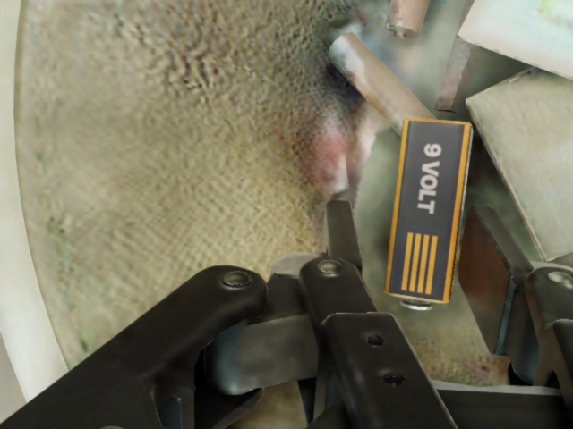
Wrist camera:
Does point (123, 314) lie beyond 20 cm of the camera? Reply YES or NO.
NO

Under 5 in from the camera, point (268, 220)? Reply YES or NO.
NO

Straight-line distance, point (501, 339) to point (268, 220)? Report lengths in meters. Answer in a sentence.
From point (501, 339) to point (268, 220) it is 0.067 m.

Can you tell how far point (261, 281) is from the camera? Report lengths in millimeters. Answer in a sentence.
The estimated depth of point (261, 281) from the camera is 118 mm.

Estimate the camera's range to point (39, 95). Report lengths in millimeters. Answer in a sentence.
Point (39, 95) has a depth from the camera of 120 mm.

